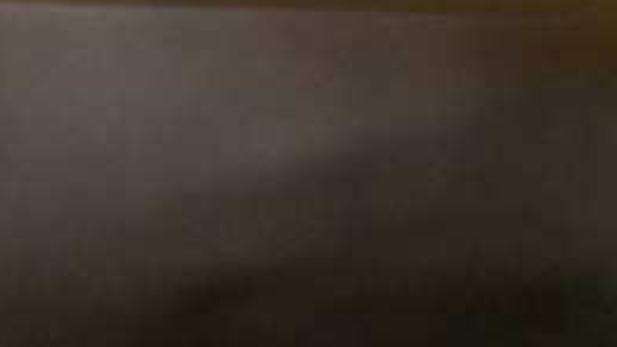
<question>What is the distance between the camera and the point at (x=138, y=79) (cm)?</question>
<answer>around 7.3cm</answer>
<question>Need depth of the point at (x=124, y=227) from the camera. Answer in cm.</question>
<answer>around 7.9cm</answer>
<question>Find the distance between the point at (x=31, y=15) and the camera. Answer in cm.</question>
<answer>around 7.1cm</answer>
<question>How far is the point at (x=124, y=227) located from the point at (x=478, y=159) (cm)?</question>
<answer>around 3.7cm</answer>
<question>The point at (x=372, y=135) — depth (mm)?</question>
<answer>around 75mm</answer>
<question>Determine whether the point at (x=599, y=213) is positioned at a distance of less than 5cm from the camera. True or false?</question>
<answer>false</answer>
